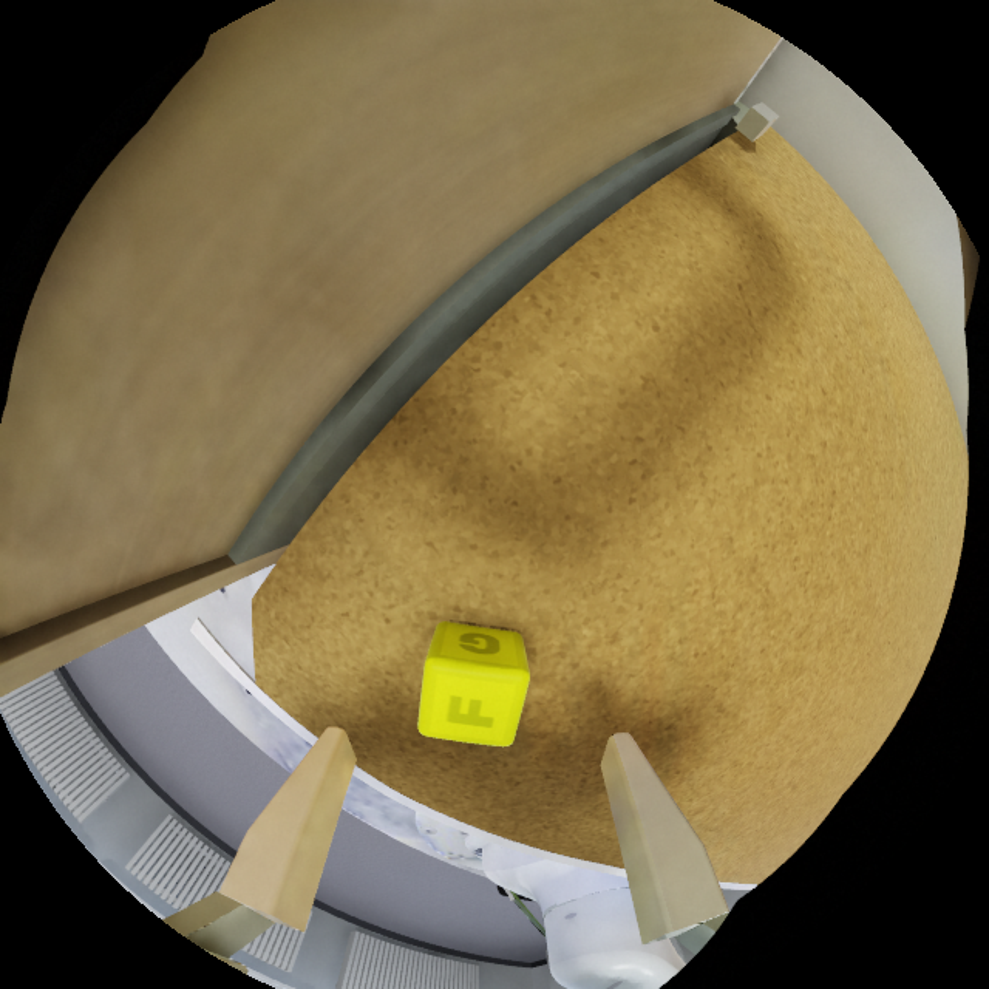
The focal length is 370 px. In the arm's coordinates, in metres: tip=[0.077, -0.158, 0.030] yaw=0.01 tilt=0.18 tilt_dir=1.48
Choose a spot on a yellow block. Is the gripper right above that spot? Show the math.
Yellow block: pixel (472, 705)
Where the gripper would land: (477, 728)
Offset right in the picture ≈ -0.001 m
Offset up in the picture ≈ 0.010 m
Picture right, in the arm's axes = (cos(yaw), sin(yaw)) = (cos(0.01), sin(0.01)) = (1.000, 0.010)
Picture up, in the arm's axes = (-sin(yaw), cos(yaw)) = (-0.010, 1.000)
Move = offset right · picture right + offset up · picture up = -0.001 · (1.000, 0.010) + 0.010 · (-0.010, 1.000) = (-0.001, 0.010) m
Goal = tip + move = (0.077, -0.158) + (-0.001, 0.010) = (0.076, -0.148) m
Length of the move = √((-0.001)² + 0.010²) = 0.010 m
Lined up (within 0.02 m)? 0.010 < 0.02, so yes
